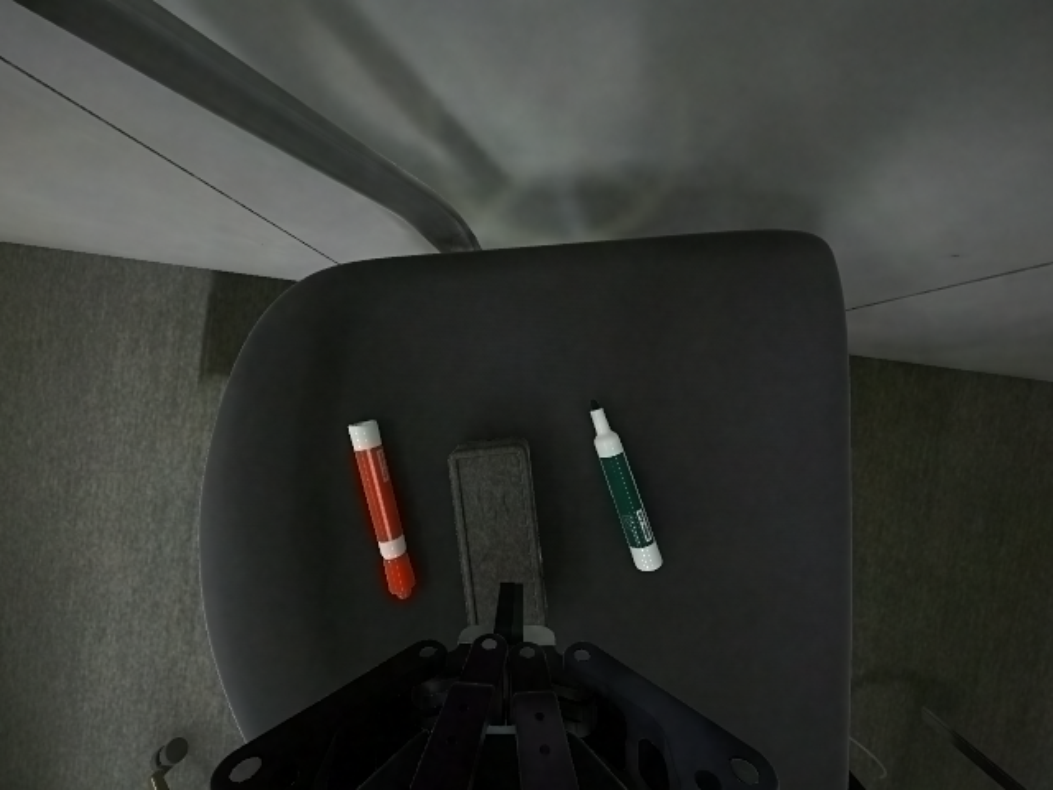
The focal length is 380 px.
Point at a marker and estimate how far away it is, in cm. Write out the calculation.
Location: (609, 458)
Edges: (593, 400), (651, 571)
Size in pixels = √((651 − 593)² + (571 − 400)²) = 181 px
Real size ≈ 11.7 cm
Depth = focal length × real size ÷ size in pixels = 380 × 11.7 ÷ 181 = 24.6 cm
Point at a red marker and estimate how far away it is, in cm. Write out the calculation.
Location: (369, 474)
Edges: (362, 422), (396, 556)
Size in pixels = √((396 − 362)² + (556 − 422)²) = 138 px
Real size ≈ 9.2 cm
Depth = focal length × real size ÷ size in pixels = 380 × 9.2 ÷ 138 = 25.3 cm
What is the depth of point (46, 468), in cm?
104.5
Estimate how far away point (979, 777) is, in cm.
104.1
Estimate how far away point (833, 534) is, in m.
0.272
